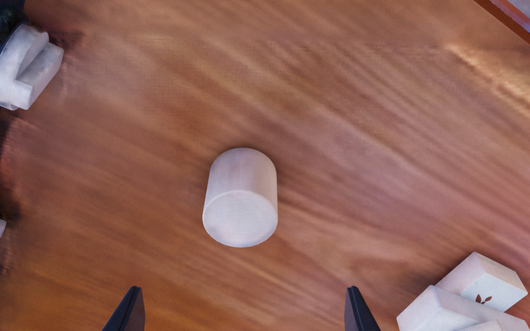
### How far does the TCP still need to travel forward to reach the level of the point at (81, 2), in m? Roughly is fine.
Around 0.07 m forward.

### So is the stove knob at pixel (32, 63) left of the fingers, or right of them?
Left, I think.

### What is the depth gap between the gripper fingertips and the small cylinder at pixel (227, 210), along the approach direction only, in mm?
Close to 50 mm.

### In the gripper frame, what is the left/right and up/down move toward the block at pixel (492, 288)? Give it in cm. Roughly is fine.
You'd move 12 cm to the right and 6 cm down.

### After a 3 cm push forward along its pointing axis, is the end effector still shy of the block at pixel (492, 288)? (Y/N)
Y.

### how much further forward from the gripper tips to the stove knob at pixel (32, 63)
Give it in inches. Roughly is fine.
Still 2 in.

